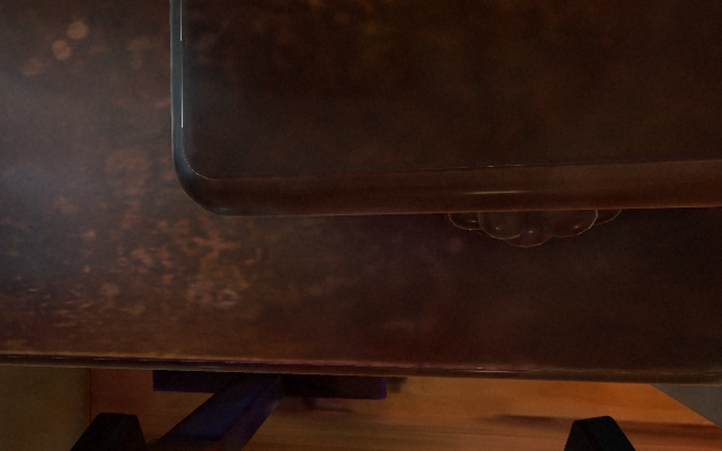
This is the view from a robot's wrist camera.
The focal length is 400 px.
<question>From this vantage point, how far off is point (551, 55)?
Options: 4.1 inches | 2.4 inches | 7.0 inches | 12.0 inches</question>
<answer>4.1 inches</answer>
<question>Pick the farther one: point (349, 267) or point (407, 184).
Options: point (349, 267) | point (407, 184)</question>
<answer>point (349, 267)</answer>
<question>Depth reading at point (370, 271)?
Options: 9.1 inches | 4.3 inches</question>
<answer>9.1 inches</answer>
